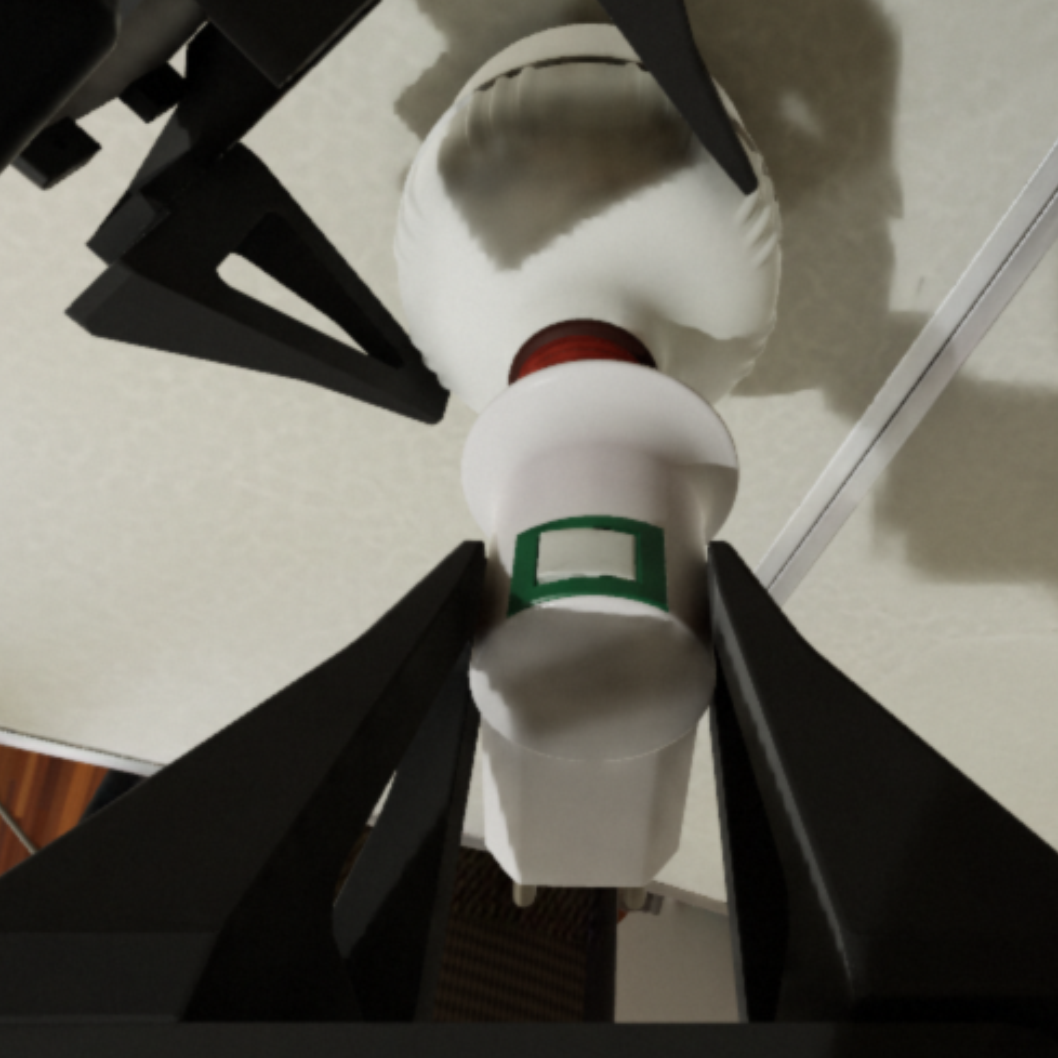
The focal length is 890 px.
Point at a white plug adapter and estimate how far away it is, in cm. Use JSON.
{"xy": [563, 771], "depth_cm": 12.5}
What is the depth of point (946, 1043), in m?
0.051
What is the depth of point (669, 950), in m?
1.626
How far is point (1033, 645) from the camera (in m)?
0.411
